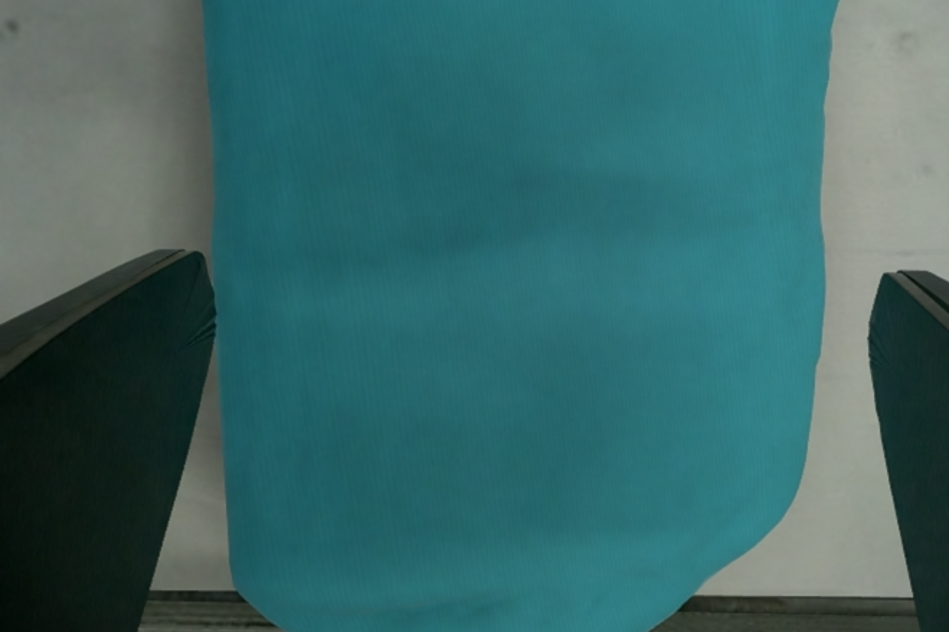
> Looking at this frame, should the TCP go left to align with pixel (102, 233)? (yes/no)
Yes.
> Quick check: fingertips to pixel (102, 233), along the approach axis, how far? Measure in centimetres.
6.5 cm.
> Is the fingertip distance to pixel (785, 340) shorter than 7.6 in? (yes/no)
Yes.
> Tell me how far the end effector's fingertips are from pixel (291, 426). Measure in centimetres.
8.5 cm.
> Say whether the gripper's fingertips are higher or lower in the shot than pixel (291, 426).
Higher.
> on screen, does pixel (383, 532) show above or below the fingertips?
Below.
